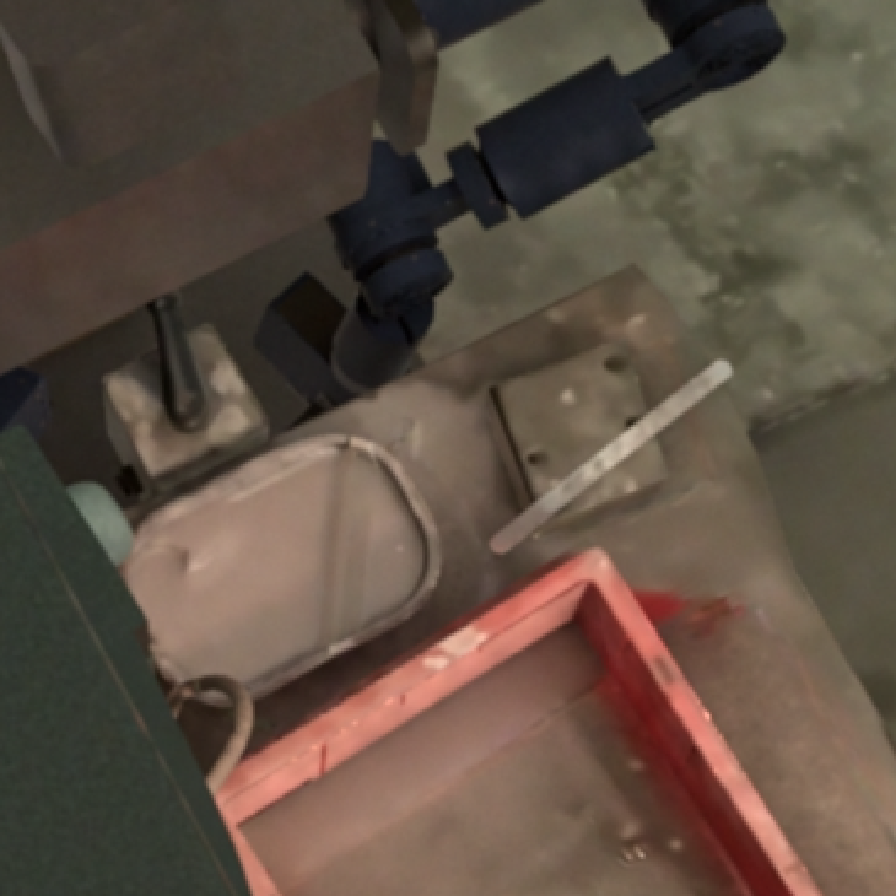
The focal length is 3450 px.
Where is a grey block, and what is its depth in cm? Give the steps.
Location: (573, 391)
Opposite edges: (501, 451), (642, 399)
Span in pixels = √((642 - 501)² + (451 - 399)²) = 150 px
Physical span ≈ 10.0 cm
Distance = focal length · physical span / span in pixels = 3450 · 10.0 / 150 = 230.0 cm
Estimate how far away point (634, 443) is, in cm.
228.6
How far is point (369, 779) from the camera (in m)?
2.23
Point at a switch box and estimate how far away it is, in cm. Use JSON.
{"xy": [136, 420], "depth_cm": 226.8}
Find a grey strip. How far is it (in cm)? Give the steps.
Location: (659, 420)
Opposite edges: (491, 549), (728, 364)
Span in pixels = √((728 - 491)² + (549 - 364)²) = 301 px
Physical span ≈ 20.5 cm
Distance = focal length · physical span / span in pixels = 3450 · 20.5 / 301 = 235.0 cm
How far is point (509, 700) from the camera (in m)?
2.25
